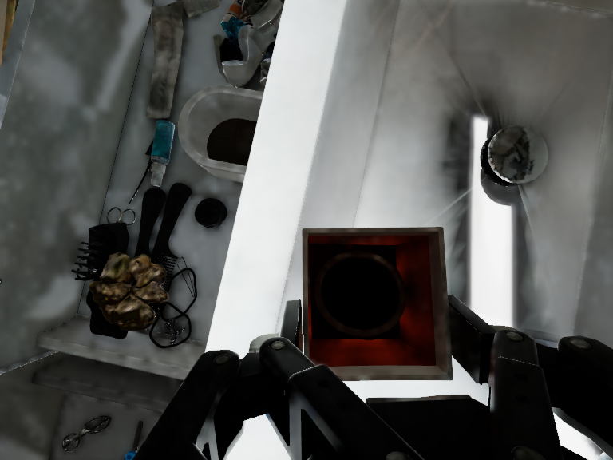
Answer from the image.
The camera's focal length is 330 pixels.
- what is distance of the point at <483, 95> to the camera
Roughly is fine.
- 39cm
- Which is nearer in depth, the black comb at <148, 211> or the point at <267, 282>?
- The point at <267, 282>
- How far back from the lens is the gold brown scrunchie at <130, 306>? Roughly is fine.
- 46cm
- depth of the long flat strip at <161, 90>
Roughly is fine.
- 53cm
